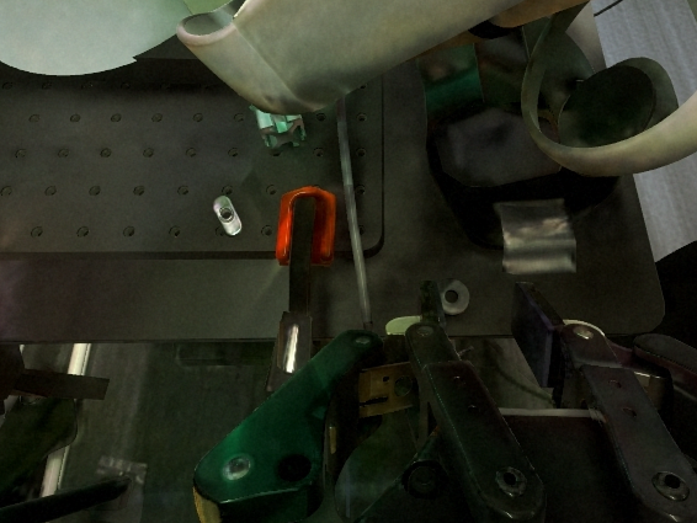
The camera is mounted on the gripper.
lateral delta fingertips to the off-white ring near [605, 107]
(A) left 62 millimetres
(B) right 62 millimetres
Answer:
B
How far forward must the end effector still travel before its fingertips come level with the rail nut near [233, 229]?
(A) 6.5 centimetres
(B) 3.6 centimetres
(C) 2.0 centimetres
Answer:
A
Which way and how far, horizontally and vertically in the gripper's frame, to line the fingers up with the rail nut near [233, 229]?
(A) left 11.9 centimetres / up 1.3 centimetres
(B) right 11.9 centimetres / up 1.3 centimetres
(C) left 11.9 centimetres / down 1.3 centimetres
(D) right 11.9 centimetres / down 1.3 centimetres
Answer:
A
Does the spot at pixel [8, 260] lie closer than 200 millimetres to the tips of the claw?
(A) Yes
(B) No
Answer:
B
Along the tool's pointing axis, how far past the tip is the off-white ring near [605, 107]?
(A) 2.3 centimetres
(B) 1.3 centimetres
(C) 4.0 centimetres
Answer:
C
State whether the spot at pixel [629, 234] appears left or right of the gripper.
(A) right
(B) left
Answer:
A
